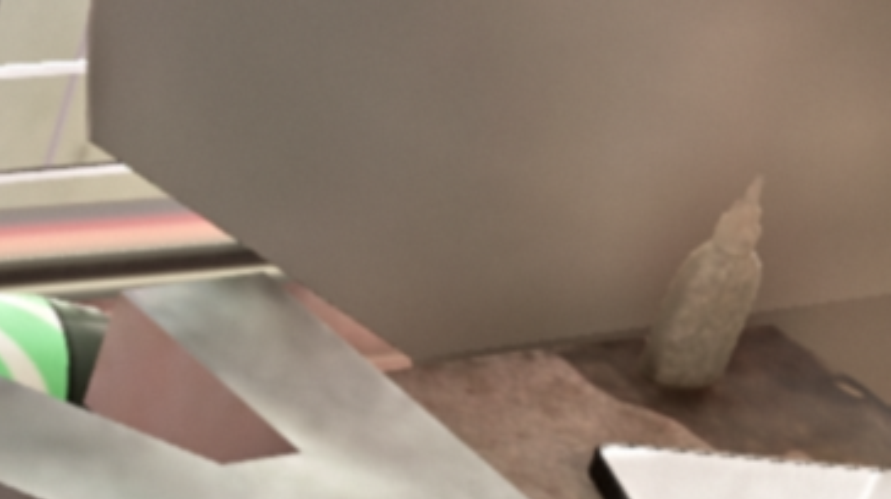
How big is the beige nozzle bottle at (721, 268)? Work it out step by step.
Actual span ≈ 9.8 cm
Endpoints: (671, 388), (764, 169)
Apparent span = √((764 − 671)² + (388 − 169)²) = 238 px
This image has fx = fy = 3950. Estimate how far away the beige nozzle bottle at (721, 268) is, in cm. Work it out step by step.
Depth = focal length × actual span ÷ apparent span = 3950 × 9.8 ÷ 238 = 162.6 cm
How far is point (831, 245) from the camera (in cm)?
171.1
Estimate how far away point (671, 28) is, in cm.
161.5
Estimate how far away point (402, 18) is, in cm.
152.3
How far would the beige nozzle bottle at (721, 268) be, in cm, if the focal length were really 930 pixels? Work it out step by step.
Depth = focal length × actual span ÷ apparent span = 930 × 9.8 ÷ 238 = 38.3 cm
